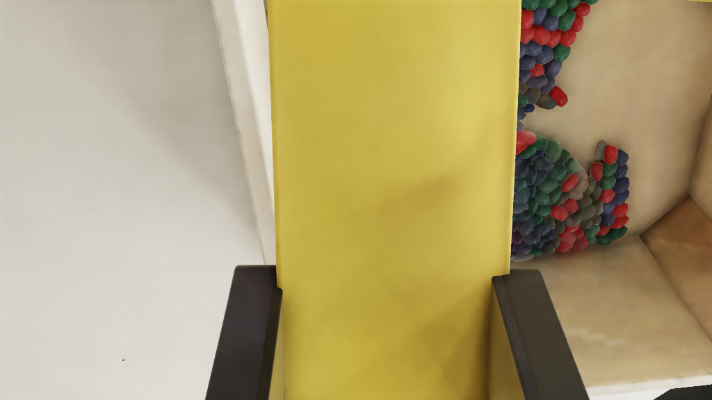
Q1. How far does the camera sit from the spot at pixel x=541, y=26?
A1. 18.3 cm.

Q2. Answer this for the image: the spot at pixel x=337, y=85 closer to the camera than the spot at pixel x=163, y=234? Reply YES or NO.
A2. YES.

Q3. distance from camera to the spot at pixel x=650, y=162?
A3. 21.6 cm.

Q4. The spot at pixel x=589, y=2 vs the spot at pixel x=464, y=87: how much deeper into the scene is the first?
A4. 9.5 cm.

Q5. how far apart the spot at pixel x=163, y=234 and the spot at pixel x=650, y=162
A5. 15.1 cm.

